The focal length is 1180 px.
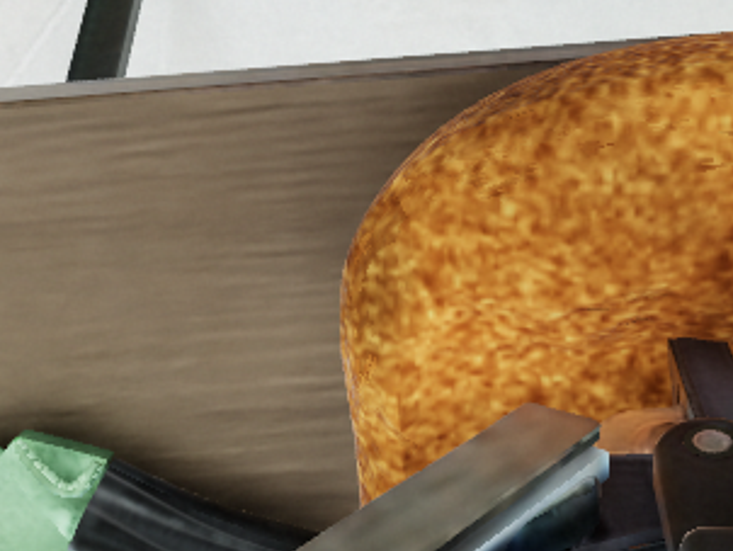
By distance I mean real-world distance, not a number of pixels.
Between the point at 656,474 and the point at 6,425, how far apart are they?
0.496 feet

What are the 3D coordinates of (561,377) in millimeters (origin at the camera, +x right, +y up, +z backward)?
(26, -13, -156)

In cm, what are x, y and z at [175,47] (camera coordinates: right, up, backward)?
(-14.7, 17.8, -92.6)

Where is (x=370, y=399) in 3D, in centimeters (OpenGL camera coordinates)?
(0.1, -1.6, -15.7)

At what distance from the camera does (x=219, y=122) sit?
209 millimetres

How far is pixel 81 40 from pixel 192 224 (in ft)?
1.805

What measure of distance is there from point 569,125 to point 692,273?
0.024m

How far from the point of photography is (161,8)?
0.916 metres

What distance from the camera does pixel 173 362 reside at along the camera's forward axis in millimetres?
227

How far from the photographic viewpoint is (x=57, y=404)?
0.765 ft

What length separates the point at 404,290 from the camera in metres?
0.151

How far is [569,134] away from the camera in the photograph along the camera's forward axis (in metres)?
0.145

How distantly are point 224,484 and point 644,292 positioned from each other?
0.115 meters

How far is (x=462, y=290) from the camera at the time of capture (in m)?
0.147

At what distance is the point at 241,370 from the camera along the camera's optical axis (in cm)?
22.6

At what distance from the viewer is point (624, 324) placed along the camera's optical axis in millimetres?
151
